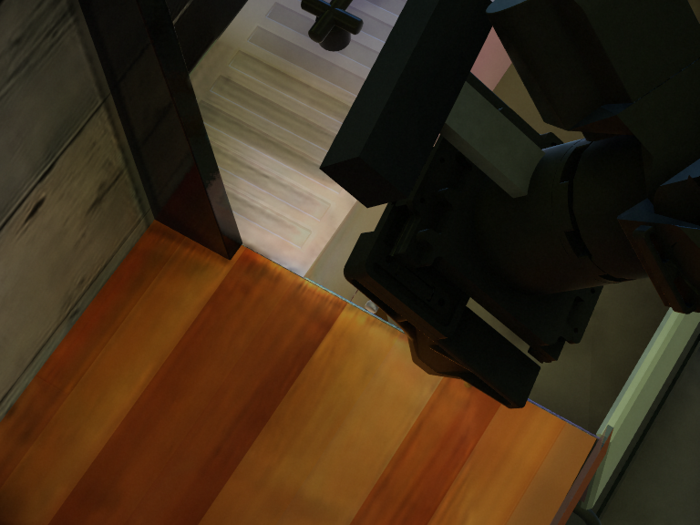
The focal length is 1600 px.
Measured from the camera, the point at (31, 148) is 66 cm away.
The distance separating the point at (545, 159) and the point at (60, 500) is roughly 29 cm.
The distance of the point at (31, 148) from the point at (463, 202) is about 18 cm.
Of the two, the point at (604, 501) and the point at (545, 159), the farther is the point at (604, 501).
